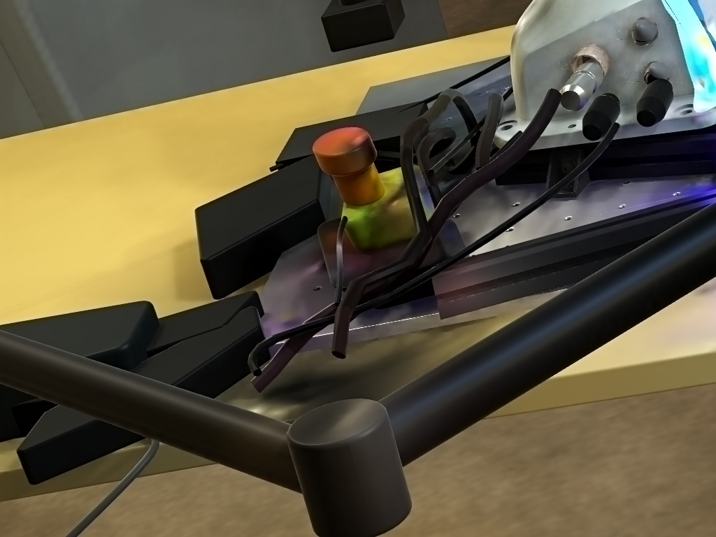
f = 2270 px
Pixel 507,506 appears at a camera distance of 279 cm.
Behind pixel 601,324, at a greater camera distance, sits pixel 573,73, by 66 cm.
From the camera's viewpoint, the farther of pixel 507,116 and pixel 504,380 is pixel 507,116.
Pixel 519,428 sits 297 cm from the camera.
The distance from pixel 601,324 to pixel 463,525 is 198 cm.
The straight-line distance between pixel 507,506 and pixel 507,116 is 129 cm.
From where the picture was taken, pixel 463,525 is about 278 cm away.
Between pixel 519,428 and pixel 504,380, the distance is 217 cm.
